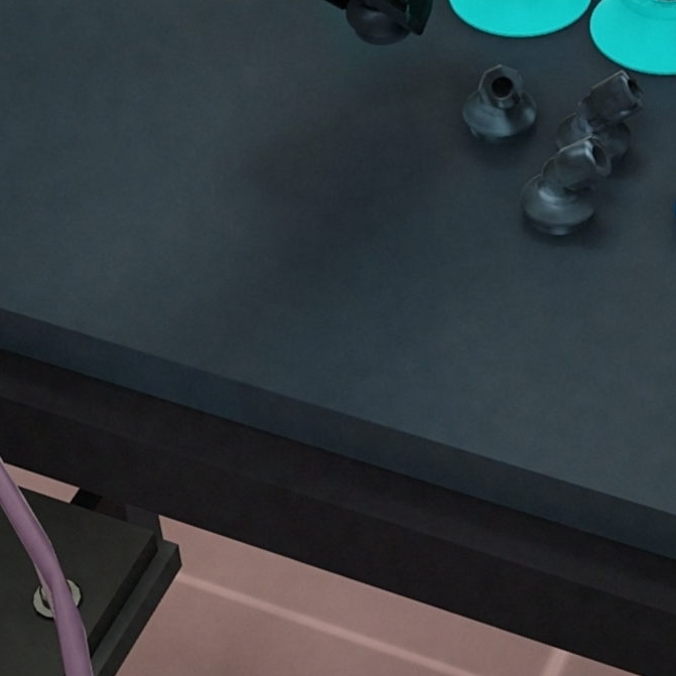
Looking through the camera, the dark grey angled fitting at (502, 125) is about 82.7 cm away.
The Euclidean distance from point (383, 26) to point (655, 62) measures 12.1 cm.
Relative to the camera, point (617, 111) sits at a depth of 80.3 cm.
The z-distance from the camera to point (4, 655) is 64.1 cm.
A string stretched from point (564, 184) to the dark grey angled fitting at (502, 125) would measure 5.6 cm.
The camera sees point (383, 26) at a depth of 82.3 cm.
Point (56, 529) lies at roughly 67.4 cm from the camera.
